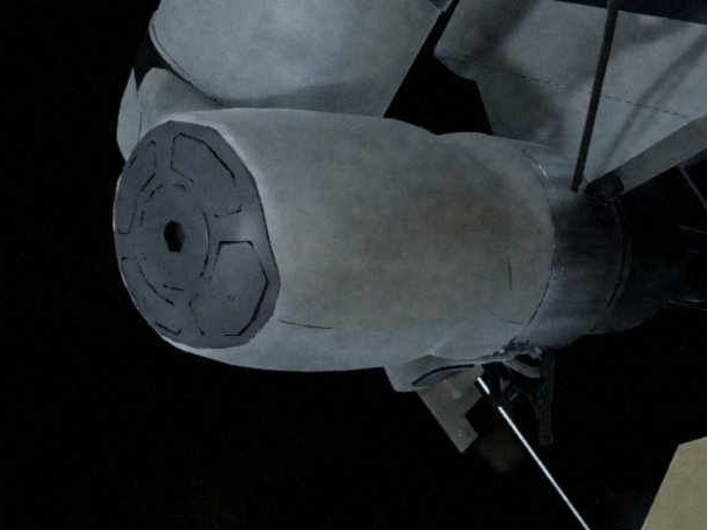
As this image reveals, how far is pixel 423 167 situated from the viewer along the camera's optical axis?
0.986ft

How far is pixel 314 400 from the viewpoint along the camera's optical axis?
18.60 inches

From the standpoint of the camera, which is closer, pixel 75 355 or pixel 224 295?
pixel 224 295

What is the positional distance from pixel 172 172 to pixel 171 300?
0.126ft

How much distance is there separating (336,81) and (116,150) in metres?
0.17

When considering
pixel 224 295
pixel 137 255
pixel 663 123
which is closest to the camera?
pixel 224 295

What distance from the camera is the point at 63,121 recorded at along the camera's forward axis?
0.45 m

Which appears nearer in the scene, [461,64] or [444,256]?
[444,256]

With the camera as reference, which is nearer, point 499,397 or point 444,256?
point 444,256

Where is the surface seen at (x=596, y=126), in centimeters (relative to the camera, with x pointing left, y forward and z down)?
(-9.4, 36.8, -5.3)

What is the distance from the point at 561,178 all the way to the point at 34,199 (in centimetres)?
23.6

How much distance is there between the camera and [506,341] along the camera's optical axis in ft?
1.14

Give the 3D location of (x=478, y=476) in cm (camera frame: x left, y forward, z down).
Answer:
(-6.7, 50.8, 11.5)

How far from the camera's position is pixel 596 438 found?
1.812 feet

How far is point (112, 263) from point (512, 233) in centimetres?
20.2

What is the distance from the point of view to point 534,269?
33.3cm

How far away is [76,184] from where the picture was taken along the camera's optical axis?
1.450 ft

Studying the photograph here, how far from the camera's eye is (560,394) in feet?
1.79

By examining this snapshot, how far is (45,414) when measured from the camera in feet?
1.34

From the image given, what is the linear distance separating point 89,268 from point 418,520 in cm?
20.8

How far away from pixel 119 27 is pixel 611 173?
0.26m

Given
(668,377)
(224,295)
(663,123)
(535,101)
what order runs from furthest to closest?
1. (668,377)
2. (535,101)
3. (663,123)
4. (224,295)

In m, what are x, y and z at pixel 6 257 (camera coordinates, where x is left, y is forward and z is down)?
(0.154, 0.417, -0.003)
